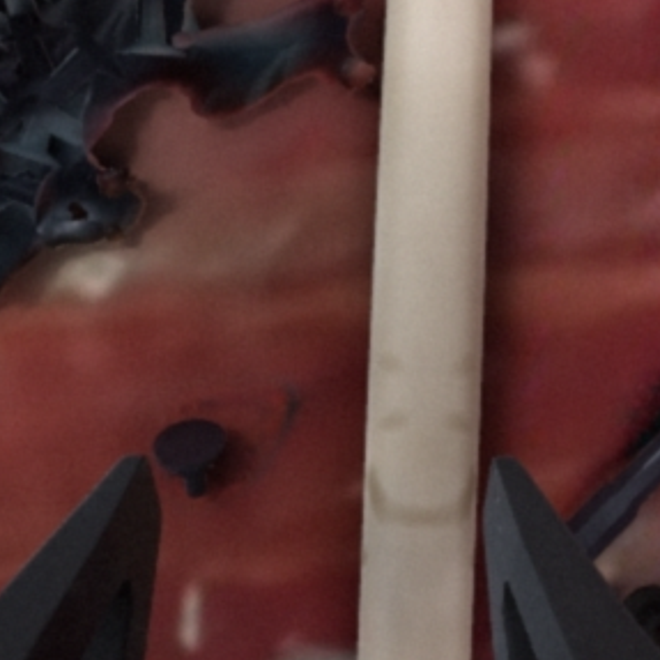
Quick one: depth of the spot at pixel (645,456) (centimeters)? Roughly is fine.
15 centimeters
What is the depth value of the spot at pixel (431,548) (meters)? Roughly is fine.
0.14 meters
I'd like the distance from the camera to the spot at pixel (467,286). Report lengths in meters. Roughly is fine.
0.13 meters
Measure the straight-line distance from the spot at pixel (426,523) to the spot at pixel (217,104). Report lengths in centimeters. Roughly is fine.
8 centimeters
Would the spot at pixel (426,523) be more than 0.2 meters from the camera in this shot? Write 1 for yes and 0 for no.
0
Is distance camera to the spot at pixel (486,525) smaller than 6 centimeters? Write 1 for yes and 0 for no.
0
